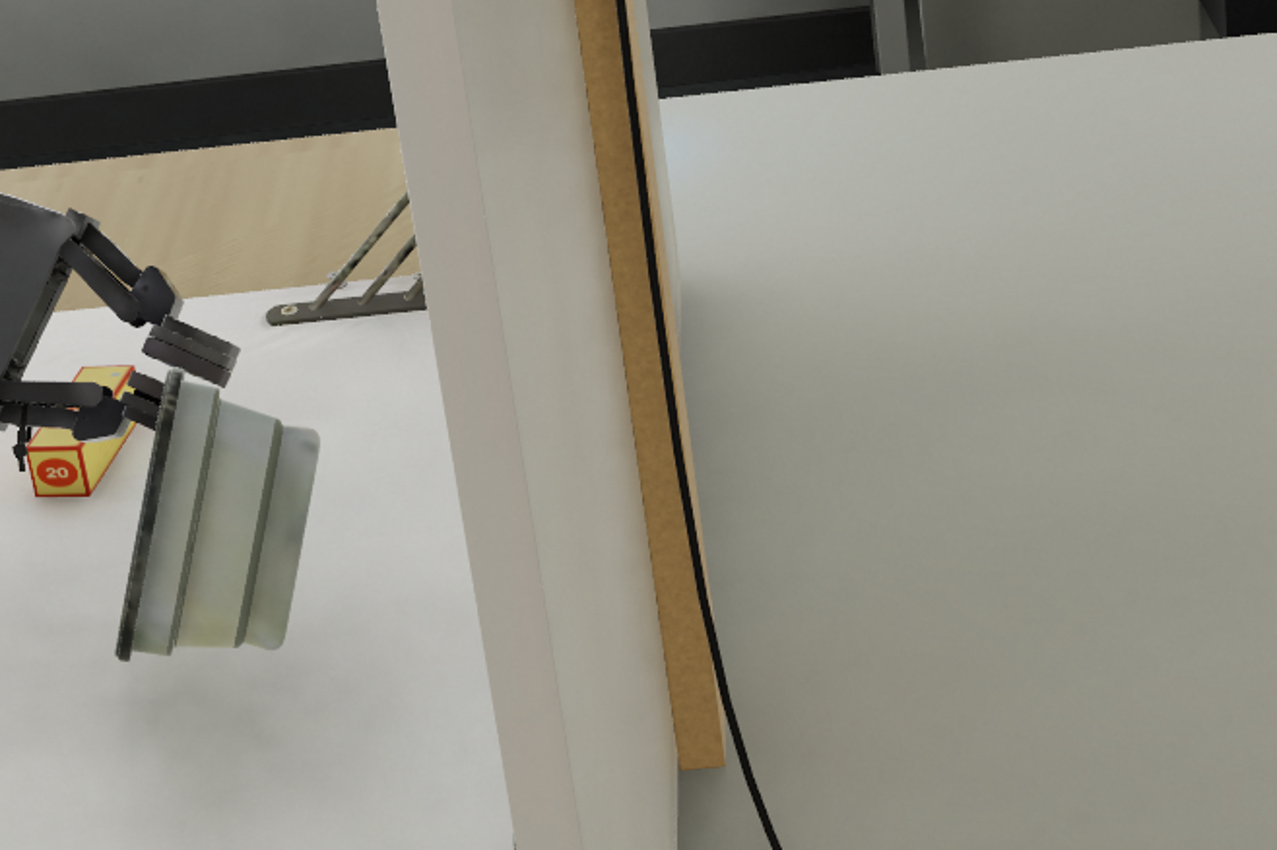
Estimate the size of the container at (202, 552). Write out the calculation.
Real span: about 9.1 cm
Edges: (199, 647), (243, 406)
Apparent span = sqrt((243 - 199)^2 + (647 - 406)^2) = 245 px
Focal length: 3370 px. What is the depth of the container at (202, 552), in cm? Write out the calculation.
Depth = focal length * real span / apparent span = 3370 * 9.1 / 245 = 125.2 cm
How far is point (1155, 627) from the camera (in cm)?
135.8
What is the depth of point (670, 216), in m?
1.668
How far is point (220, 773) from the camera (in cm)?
132.1
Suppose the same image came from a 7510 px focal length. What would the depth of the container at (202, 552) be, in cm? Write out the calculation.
Depth = focal length * real span / apparent span = 7510 * 9.1 / 245 = 278.9 cm
